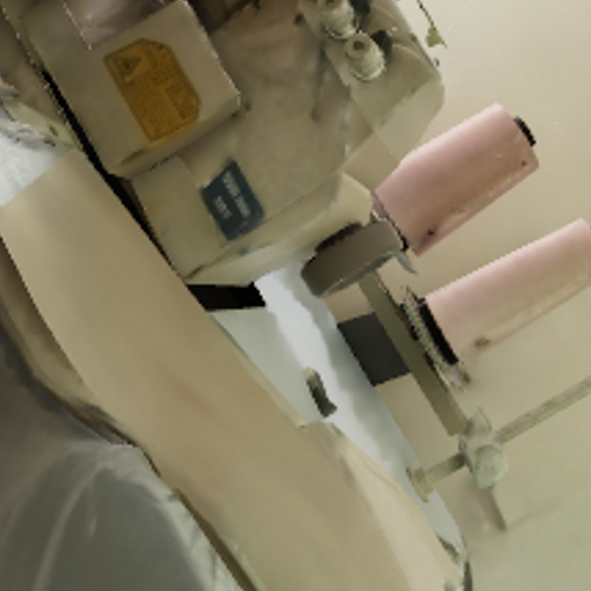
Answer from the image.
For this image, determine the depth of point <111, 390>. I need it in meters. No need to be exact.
~0.35 meters.
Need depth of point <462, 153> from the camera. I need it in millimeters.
~732 millimeters.
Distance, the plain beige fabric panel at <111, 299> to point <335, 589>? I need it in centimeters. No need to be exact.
~18 centimeters.
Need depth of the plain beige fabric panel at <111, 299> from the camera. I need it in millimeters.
~395 millimeters.
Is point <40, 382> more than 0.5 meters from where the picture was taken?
No.
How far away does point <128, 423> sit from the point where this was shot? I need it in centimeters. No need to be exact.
~35 centimeters.
